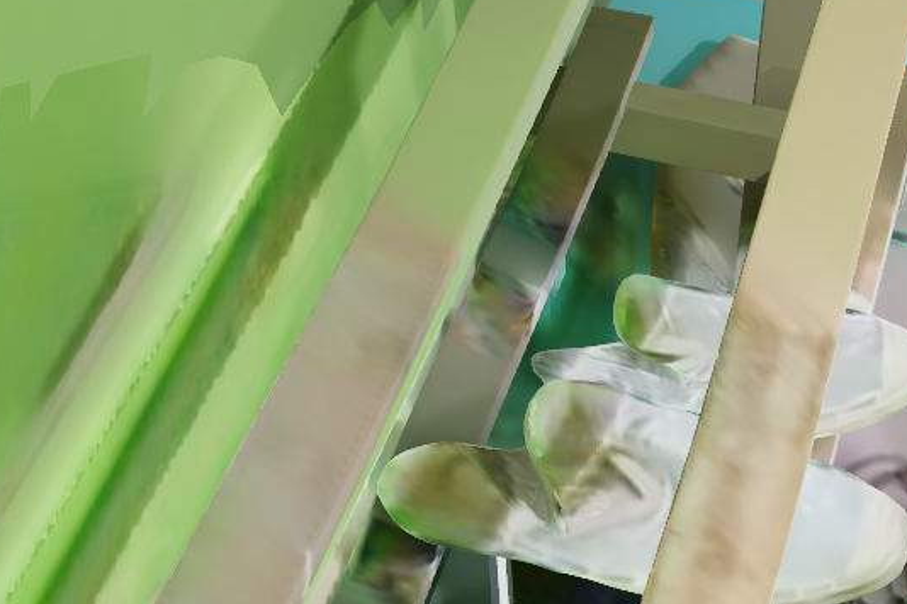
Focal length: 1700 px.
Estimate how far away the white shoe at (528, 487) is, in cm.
84.1
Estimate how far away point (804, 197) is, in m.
0.682
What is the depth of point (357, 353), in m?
0.646
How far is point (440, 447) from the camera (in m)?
0.832
